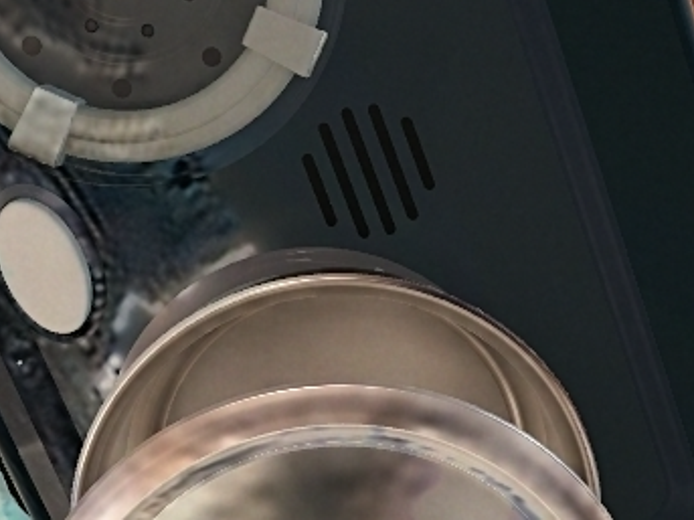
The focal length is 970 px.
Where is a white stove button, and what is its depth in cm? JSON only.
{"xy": [43, 264], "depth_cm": 20.3}
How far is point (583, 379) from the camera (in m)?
0.219
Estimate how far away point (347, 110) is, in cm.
20.5
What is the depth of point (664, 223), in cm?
21.1
